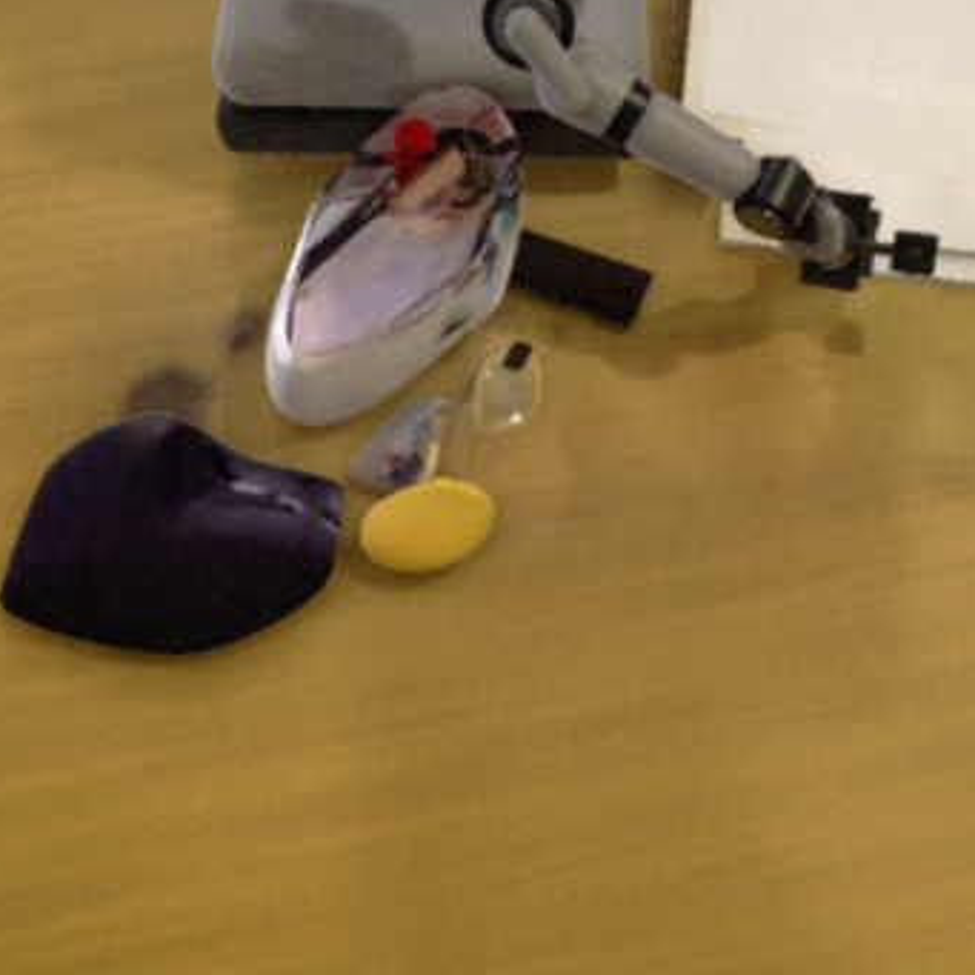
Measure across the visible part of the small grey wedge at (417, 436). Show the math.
True size ≈ 12.5 cm
Endpoints: (371, 491), (448, 401)
Apparent size = √((448 - 371)² + (491 - 401)²) = 118 px
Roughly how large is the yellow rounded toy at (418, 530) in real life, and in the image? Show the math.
True size ≈ 13.2 cm
Endpoints: (369, 555), (488, 495)
Apparent size = √((488 - 369)² + (555 - 495)²) = 133 px
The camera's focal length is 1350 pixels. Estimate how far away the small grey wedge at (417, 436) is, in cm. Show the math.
Distance = focal length · true size / apparent size = 1350 · 12.5 / 118 = 143.0 cm
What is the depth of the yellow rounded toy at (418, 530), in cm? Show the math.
Distance = focal length · true size / apparent size = 1350 · 13.2 / 133 = 134.0 cm
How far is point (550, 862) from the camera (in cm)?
118.9
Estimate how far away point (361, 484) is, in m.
1.372
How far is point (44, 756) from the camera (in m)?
1.243
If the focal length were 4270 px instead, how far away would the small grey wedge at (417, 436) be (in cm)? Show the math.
Distance = focal length · true size / apparent size = 4270 · 12.5 / 118 = 452.3 cm
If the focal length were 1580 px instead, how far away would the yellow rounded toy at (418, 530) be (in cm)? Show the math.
Distance = focal length · true size / apparent size = 1580 · 13.2 / 133 = 156.8 cm
